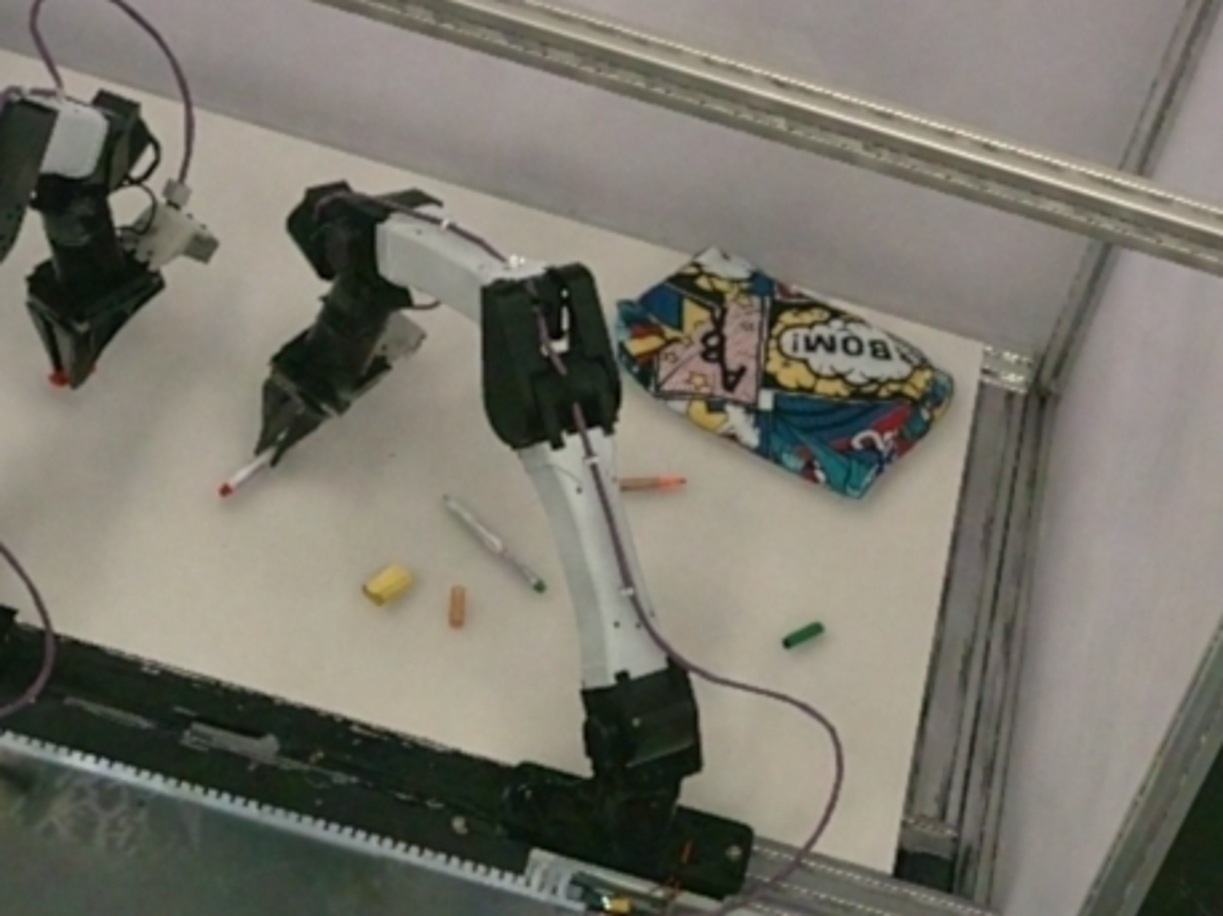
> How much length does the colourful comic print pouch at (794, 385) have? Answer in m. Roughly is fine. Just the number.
0.3
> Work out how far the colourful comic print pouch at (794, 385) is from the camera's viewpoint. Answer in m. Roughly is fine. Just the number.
3.0
